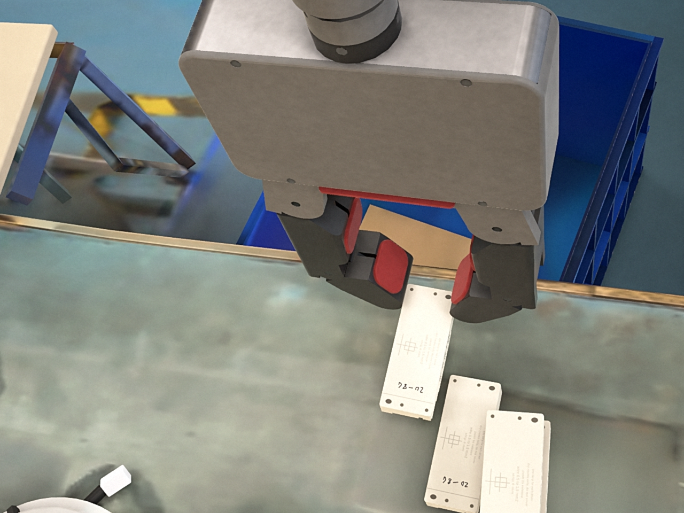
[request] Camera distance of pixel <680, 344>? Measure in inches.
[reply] 26.6
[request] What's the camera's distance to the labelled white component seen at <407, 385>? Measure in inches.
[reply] 25.6
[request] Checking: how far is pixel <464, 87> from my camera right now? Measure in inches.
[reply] 16.3
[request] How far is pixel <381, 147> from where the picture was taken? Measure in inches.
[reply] 18.7
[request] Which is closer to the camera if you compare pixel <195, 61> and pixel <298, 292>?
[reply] pixel <195, 61>
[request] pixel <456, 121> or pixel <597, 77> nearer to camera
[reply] pixel <456, 121>
